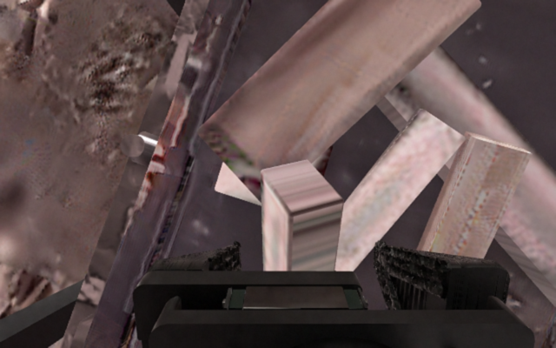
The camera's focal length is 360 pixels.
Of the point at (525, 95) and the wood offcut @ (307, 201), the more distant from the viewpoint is the point at (525, 95).
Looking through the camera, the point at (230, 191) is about 0.240 metres away.
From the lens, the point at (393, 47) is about 0.203 metres away.
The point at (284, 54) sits 0.210 metres from the camera.
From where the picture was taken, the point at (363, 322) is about 0.093 metres away.
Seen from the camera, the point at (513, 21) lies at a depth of 0.254 metres.
